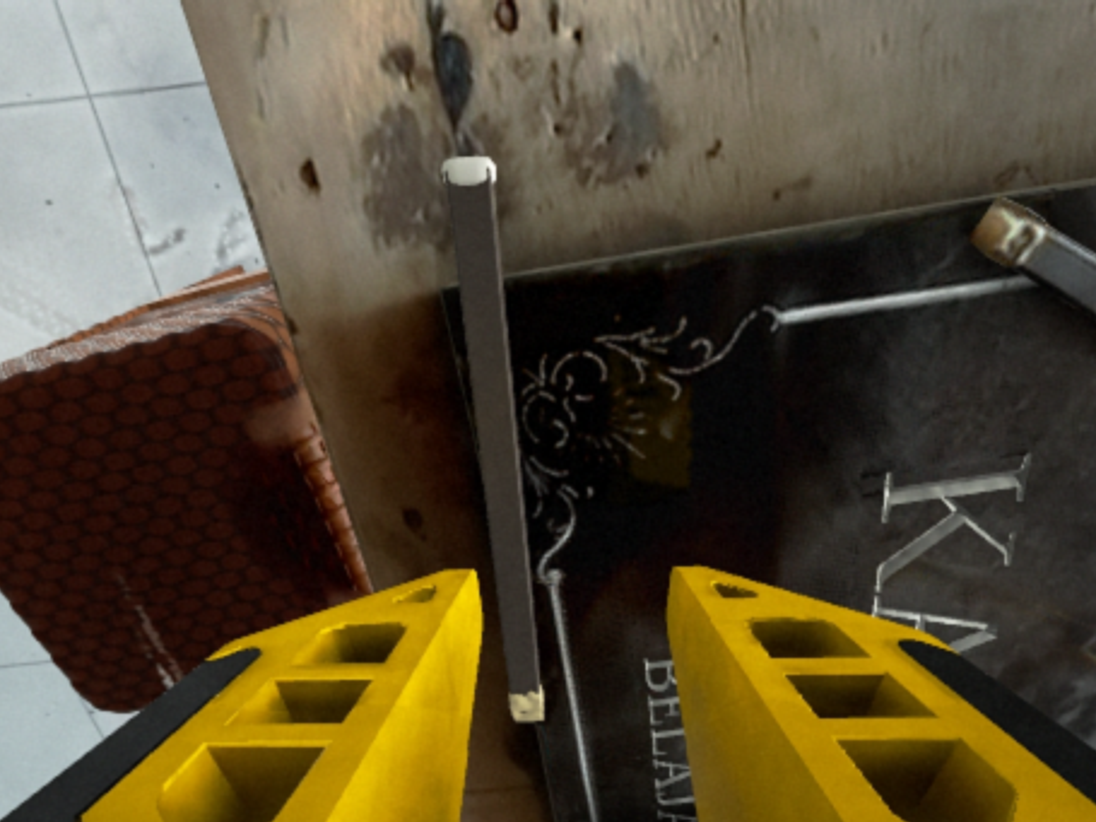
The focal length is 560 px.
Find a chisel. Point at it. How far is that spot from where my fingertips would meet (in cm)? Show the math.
Where the fingertips would meet: at (574, 593), depth ≈ 9.7 cm
Chisel: at (516, 582), depth ≈ 13.1 cm
Forward = object depth - fingertip depth = 13.1 - 9.7 = 3.4 cm
Right of the fingertips ≈ -1.3 cm
Down from the fingertips ≈ 0.4 cm
Total distance = √(forward² + right² + down²) = √(3.4² + (-1.3)² + 0.4²) = 3.7 cm
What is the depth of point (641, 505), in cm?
12.9
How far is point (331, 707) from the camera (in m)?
0.063
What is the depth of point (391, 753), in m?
0.055
